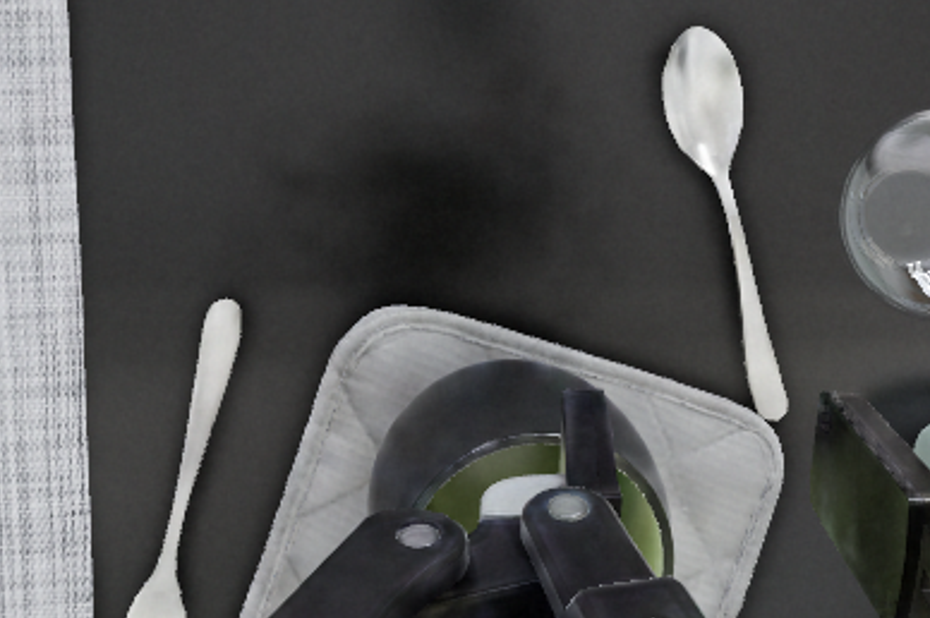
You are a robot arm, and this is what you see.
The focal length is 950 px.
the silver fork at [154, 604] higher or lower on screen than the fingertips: lower
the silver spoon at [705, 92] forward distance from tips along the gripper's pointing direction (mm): 255
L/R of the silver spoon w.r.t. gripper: right
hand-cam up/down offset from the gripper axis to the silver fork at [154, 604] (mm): 168 down
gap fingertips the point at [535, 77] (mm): 255
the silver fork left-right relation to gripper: left
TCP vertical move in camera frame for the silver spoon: up
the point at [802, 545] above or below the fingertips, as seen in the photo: below
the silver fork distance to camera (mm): 391
